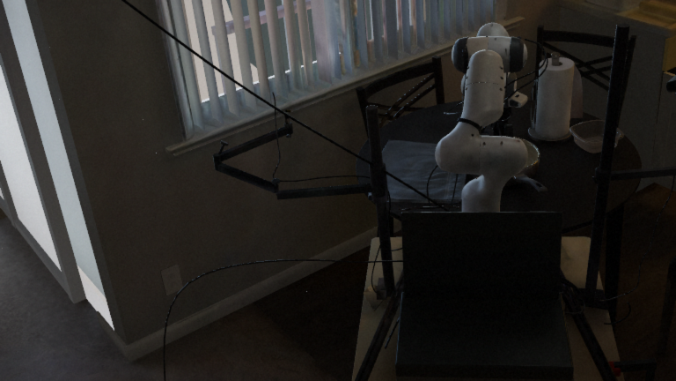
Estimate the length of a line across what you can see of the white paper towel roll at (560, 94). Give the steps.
Actual size: about 30.2 cm
Edges: (558, 136), (562, 57)
Size in the image = sqrt((562 - 558)^2 + (136 - 57)^2) = 79 px
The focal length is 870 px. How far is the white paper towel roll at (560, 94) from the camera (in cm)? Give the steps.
Depth = focal length * actual size / size in the image = 870 * 30.2 / 79 = 332.6 cm
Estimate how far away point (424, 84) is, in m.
3.88
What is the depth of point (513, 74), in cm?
295.0
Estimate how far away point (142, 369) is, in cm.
355.0
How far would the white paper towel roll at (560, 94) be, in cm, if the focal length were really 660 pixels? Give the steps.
Depth = focal length * actual size / size in the image = 660 * 30.2 / 79 = 252.3 cm
